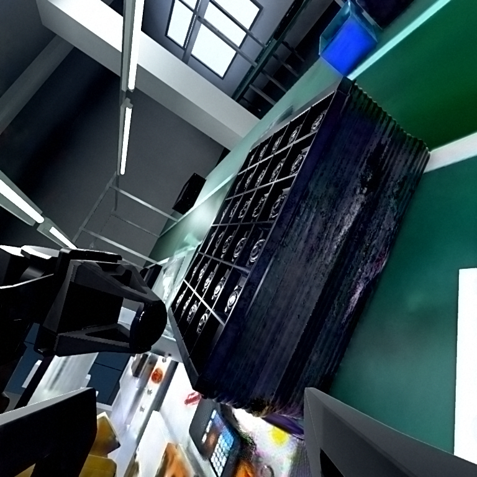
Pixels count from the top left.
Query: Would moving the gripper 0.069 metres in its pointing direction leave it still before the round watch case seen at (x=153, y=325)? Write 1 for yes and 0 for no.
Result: 1
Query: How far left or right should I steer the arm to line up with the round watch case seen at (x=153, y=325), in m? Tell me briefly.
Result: 0.066 metres left, approximately.
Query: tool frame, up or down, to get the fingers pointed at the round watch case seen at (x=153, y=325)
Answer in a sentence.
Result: You'd move down.
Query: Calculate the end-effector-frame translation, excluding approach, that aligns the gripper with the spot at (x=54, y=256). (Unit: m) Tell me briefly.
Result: Just 0.179 metres left and 0.018 metres up.
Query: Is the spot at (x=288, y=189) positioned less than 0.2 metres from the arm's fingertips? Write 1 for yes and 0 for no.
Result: 0
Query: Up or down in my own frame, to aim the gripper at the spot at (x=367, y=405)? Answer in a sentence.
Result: Move the gripper down.
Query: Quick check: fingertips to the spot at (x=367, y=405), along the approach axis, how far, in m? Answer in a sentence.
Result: That'd be 0.248 metres.
